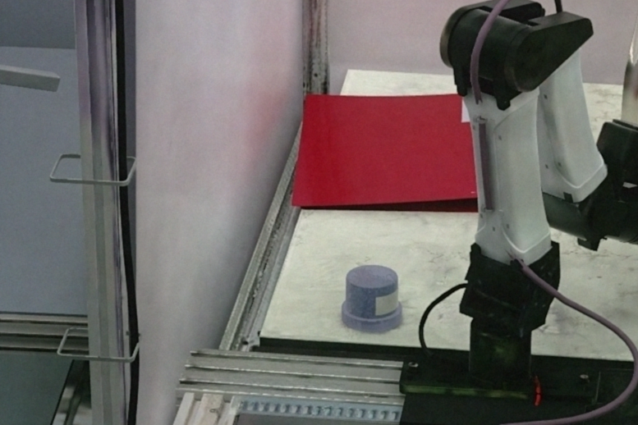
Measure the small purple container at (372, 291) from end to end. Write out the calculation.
Actual size ≈ 7.5 cm
Endpoints: (371, 265), (371, 332)
Size in the image = 332 - 265 = 67 px
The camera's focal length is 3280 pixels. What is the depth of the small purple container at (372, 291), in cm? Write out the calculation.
Depth = focal length × actual size / size in the image = 3280 × 7.5 / 67 = 367.2 cm
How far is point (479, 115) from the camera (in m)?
3.173
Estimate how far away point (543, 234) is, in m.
3.251
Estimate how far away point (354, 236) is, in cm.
364.3
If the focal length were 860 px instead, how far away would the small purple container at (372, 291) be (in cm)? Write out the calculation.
Depth = focal length × actual size / size in the image = 860 × 7.5 / 67 = 96.3 cm
